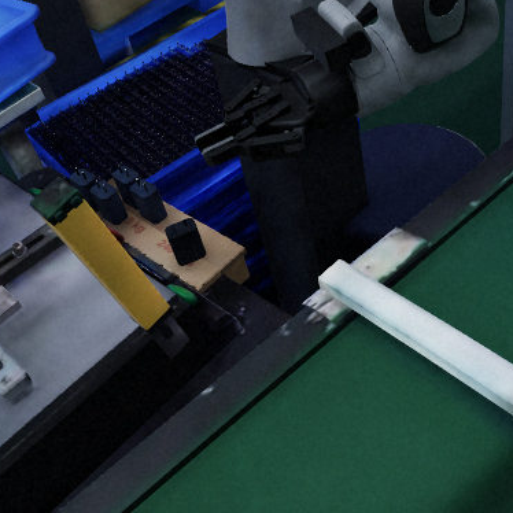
Would the yellow light curtain seen at x=140, y=299 go between two walls 0.06 m apart? (Y/N)
Y.
In terms of depth, which comes first from the camera: the brown cardboard seen at x=217, y=255 or the yellow light curtain seen at x=140, y=299?
yellow light curtain
